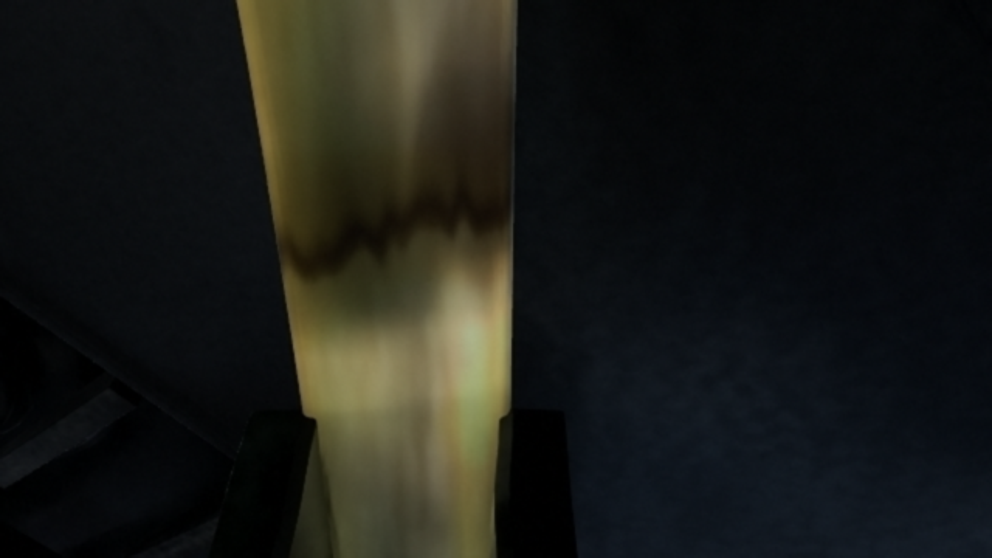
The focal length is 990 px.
> What's the spacing between the jaw tips and the stovetop grate at pixel (36, 442)?
around 24.0 centimeters
